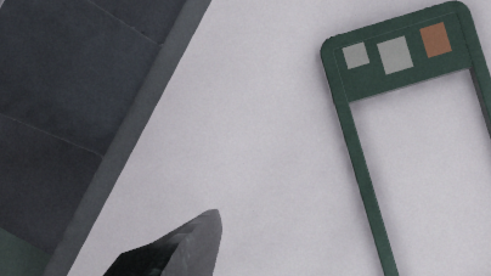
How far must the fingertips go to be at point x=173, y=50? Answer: 15.7 centimetres
